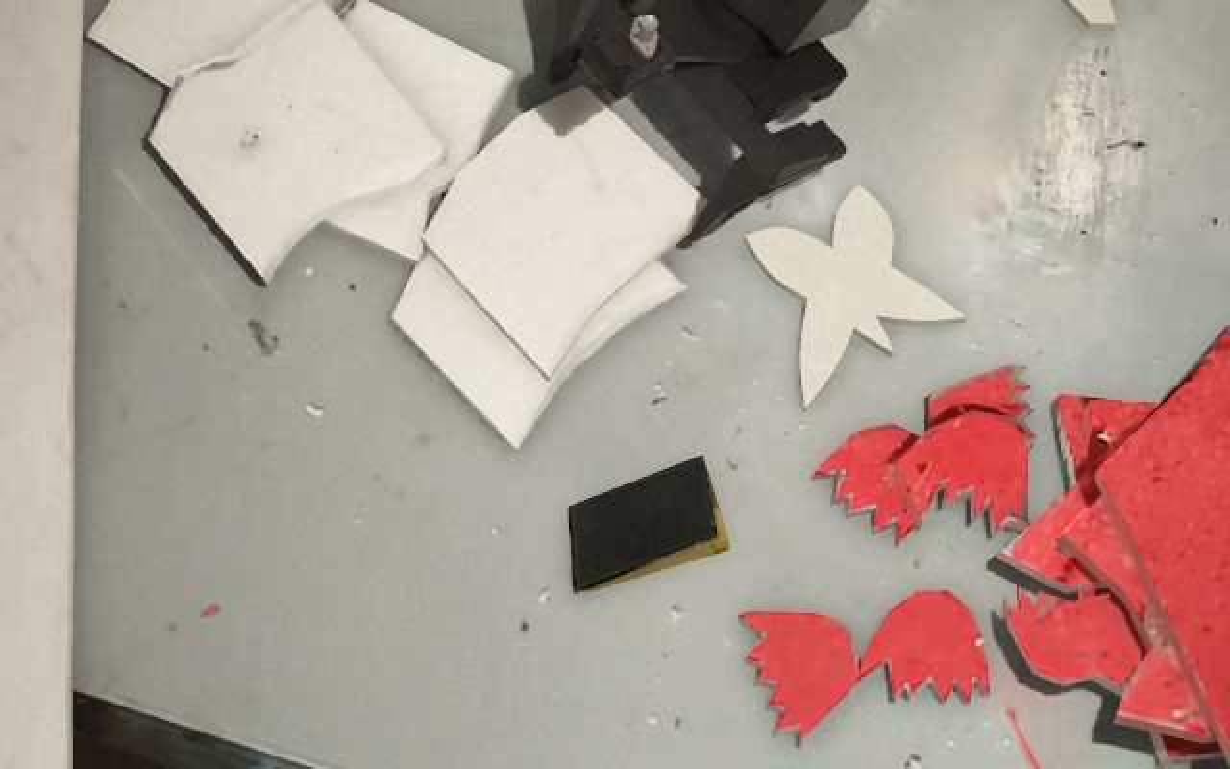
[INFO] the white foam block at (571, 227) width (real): 0.11 m
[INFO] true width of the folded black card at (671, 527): 0.04 m
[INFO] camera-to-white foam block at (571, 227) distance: 1.86 m
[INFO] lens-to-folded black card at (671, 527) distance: 1.83 m
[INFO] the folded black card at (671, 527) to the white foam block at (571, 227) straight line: 0.15 m
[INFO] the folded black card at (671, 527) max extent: 0.07 m
